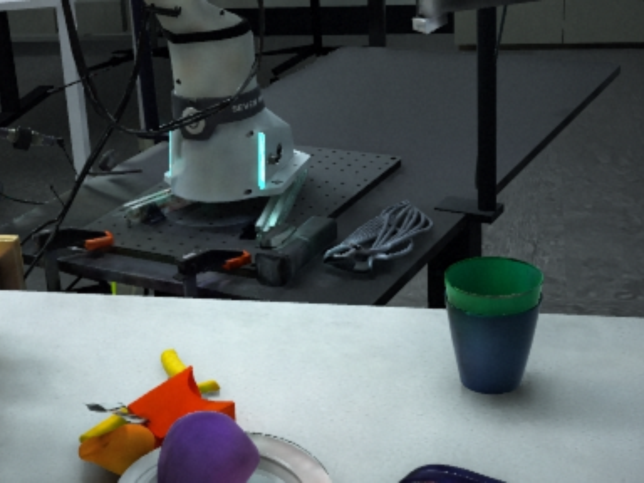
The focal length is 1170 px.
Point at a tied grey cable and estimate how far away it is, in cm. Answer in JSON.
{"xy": [388, 217], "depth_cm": 157.3}
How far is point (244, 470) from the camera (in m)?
0.821
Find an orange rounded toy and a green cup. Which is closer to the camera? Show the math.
Orange rounded toy: at (126, 448), depth ≈ 87.6 cm
Green cup: at (472, 290), depth ≈ 99.7 cm
Compare the depths: 87.6 < 99.7
Closer: orange rounded toy
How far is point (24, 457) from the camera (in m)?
0.931
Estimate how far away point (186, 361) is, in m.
1.061
